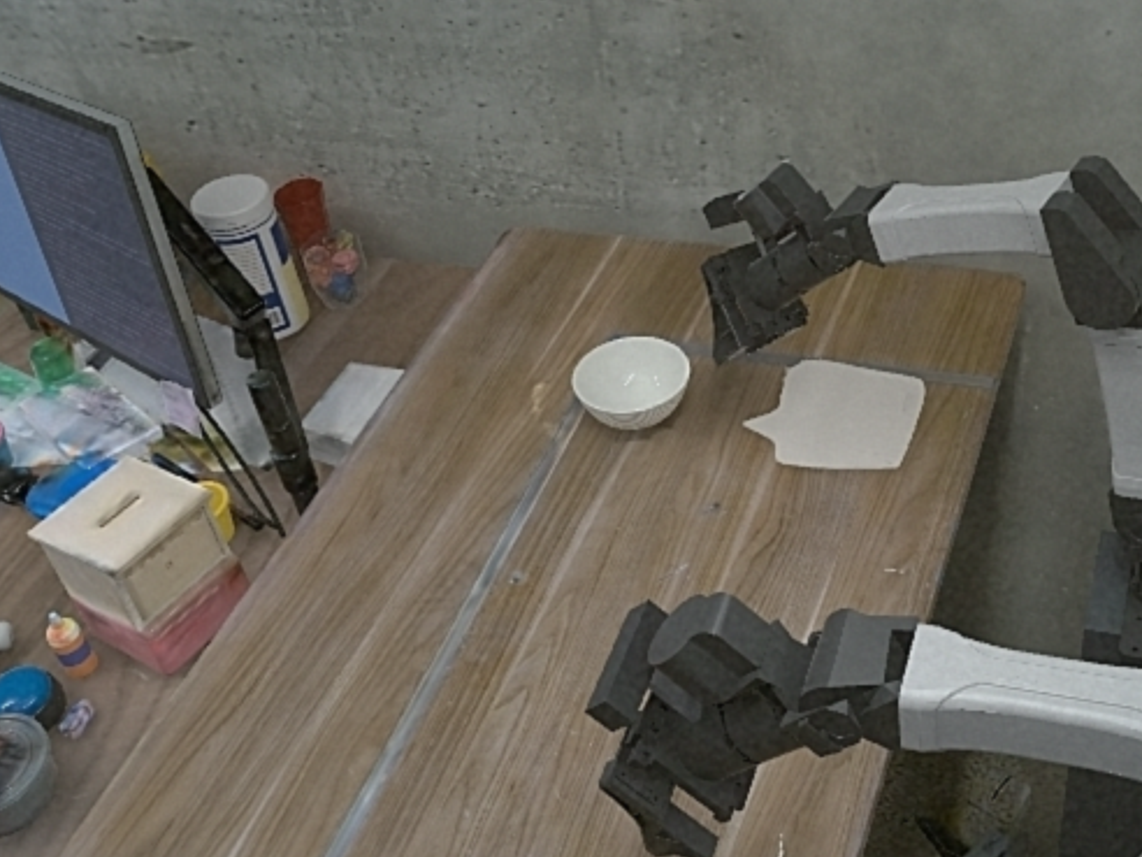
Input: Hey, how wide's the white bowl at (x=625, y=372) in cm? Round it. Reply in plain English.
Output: It's about 14 centimetres across.
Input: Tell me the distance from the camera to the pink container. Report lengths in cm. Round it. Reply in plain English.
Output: Depth: 170 centimetres.
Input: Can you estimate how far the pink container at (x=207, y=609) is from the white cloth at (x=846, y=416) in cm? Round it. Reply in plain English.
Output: Close to 78 centimetres.
